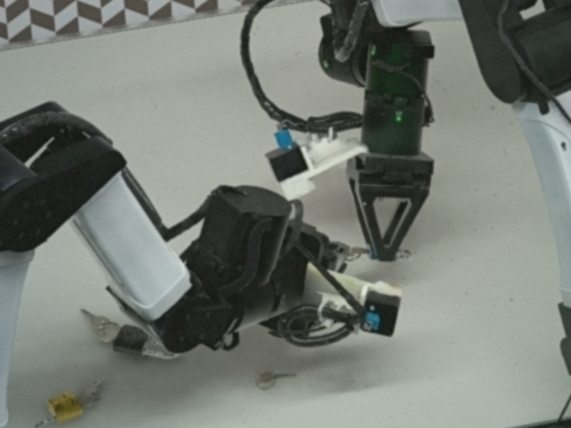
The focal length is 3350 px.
Tell me the distance from the viewpoint to the spot at pixel x=37, y=346.
Around 3.11 m.
Tell me the distance from the viewpoint to the gold padlock seen at x=69, y=404.
Around 3.03 m.
Tell me the distance from the viewpoint to the spot at pixel x=500, y=65.
Around 2.84 m.
Tell me the distance from the viewpoint to the spot at pixel x=454, y=221.
Around 3.24 m.
